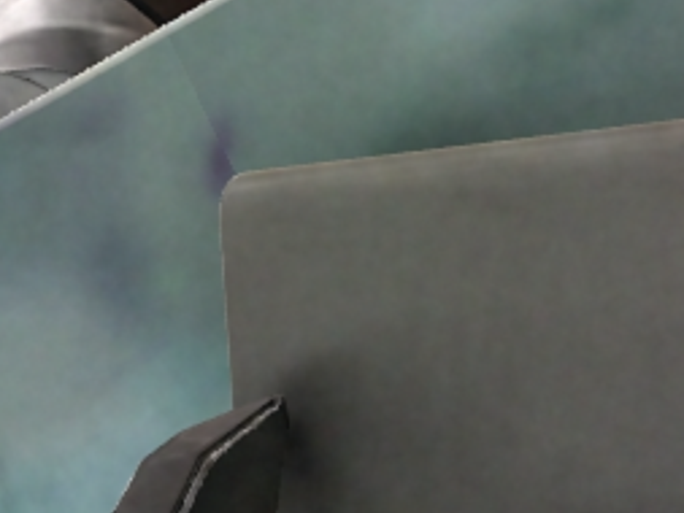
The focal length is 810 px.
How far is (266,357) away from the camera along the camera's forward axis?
0.426ft

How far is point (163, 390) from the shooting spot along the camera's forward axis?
19.8cm

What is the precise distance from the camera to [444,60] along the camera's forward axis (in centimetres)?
17.9

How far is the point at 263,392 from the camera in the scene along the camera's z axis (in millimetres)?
130

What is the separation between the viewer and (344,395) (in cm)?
12.3
